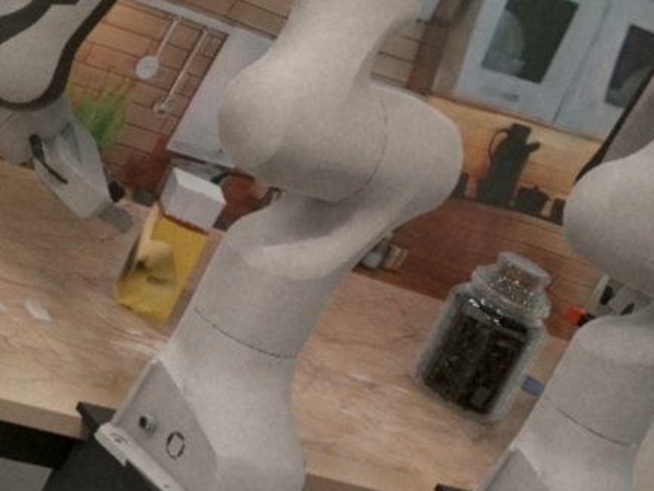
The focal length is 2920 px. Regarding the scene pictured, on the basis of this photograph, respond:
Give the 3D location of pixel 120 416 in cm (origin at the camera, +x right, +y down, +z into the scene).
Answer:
(-18.6, 15.3, 262.6)

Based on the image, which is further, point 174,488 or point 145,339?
point 145,339

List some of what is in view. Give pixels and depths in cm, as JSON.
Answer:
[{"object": "yellow jar", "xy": [172, 260], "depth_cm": 299.2}, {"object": "glass jar", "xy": [464, 349], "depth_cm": 319.9}]

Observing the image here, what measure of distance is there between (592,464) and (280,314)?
43.9 cm

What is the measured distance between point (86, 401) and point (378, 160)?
374 millimetres

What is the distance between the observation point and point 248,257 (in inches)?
101.22

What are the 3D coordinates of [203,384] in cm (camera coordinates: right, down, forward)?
(-10.9, 12.3, 257.9)

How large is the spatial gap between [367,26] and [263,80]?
0.366 feet

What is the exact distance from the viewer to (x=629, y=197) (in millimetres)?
2795

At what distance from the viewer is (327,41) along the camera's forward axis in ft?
8.289

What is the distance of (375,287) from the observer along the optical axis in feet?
11.605

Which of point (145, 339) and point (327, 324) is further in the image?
point (327, 324)

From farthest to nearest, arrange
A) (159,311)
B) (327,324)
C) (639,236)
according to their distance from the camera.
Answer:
(327,324) > (159,311) > (639,236)

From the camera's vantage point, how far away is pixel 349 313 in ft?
11.090

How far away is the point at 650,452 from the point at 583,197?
0.712m

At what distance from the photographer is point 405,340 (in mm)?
3387

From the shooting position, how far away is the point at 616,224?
279.2 centimetres

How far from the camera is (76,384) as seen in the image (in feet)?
8.930
